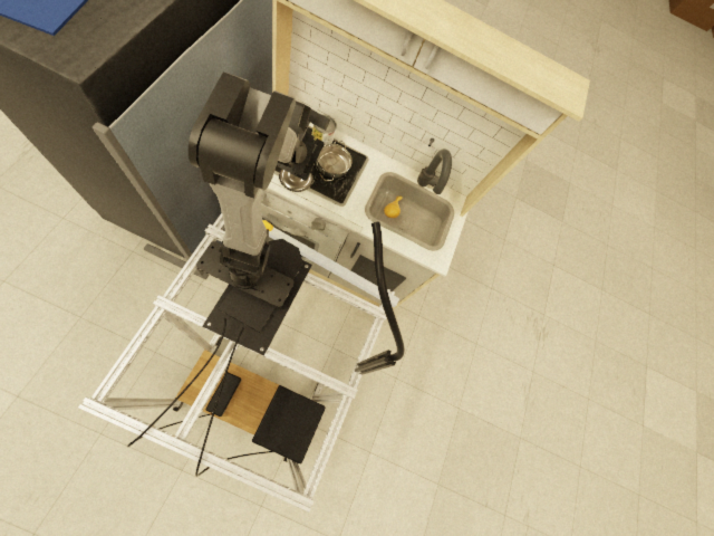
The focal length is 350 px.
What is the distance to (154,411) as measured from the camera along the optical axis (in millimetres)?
1277

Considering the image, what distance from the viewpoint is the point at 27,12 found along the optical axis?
68.8cm

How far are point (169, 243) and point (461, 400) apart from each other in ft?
4.54

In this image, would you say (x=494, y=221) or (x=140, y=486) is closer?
(x=140, y=486)

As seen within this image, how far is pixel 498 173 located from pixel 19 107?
118.8 centimetres

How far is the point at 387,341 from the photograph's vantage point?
1.56 m

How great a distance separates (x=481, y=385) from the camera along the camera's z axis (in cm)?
158.7

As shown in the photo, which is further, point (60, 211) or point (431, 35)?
point (60, 211)

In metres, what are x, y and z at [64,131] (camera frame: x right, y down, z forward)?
(-0.728, -0.340, 0.877)

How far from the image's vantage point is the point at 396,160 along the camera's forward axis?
1055 millimetres

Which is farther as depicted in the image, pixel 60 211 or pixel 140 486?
pixel 60 211

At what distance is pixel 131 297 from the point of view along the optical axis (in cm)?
139.0

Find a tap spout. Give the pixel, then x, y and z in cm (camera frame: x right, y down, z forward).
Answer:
(440,155), at (21.4, -28.9, 90.8)

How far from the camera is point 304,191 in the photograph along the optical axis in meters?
0.95

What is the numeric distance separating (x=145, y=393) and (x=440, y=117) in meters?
1.35

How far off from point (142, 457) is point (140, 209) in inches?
33.53

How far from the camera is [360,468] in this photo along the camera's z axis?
53.68 inches

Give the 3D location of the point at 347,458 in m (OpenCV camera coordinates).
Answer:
(-0.037, 0.736, 1.365)

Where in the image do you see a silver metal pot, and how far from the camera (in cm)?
(328, 163), 99.1 cm
